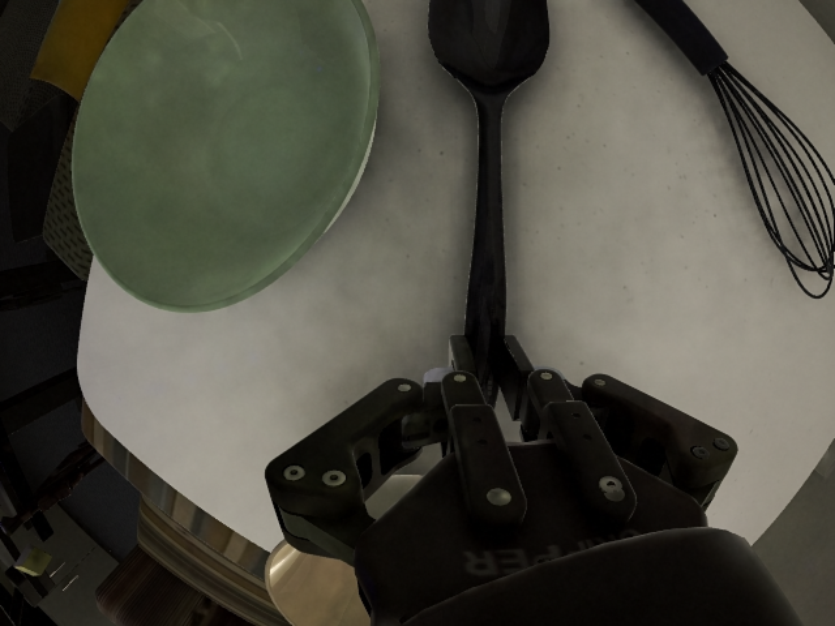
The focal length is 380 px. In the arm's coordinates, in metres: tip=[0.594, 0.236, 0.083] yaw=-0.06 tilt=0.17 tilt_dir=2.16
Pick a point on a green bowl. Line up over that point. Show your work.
Green bowl: pixel (265, 144)
Spot straight below the gripper: (478, 339)
Offset right in the picture ≈ -0.111 m
Offset up in the picture ≈ 0.102 m
Picture right, in the arm's axes = (cos(yaw), sin(yaw)) = (cos(-0.06), sin(-0.06)) = (0.998, -0.060)
Picture up, in the arm's axes = (-sin(yaw), cos(yaw)) = (0.060, 0.998)
Move = offset right × picture right + offset up × picture up = -0.111 × (0.998, -0.060) + 0.102 × (0.060, 0.998) = (-0.105, 0.108) m
New position = tip + move = (0.594, 0.236) + (-0.105, 0.108) = (0.489, 0.344) m
Length of the move = √((-0.105)² + 0.108²) = 0.151 m
Lined up to begin with (within 0.02 m)? 0.151 ≥ 0.02, so no
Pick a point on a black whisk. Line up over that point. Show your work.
Black whisk: pixel (685, 25)
Spot straight below the gripper: (478, 339)
Offset right in the picture ≈ 0.105 m
Offset up in the picture ≈ 0.171 m
Picture right, in the arm's axes = (cos(yaw), sin(yaw)) = (cos(-0.06), sin(-0.06)) = (0.998, -0.060)
Picture up, in the arm's axes = (-sin(yaw), cos(yaw)) = (0.060, 0.998)
Move = offset right × picture right + offset up × picture up = 0.105 × (0.998, -0.060) + 0.171 × (0.060, 0.998) = (0.115, 0.164) m
New position = tip + move = (0.594, 0.236) + (0.115, 0.164) = (0.709, 0.400) m
Length of the move = √(0.115² + 0.164²) = 0.200 m
Lined up to begin with (within 0.02 m)? 0.200 ≥ 0.02, so no
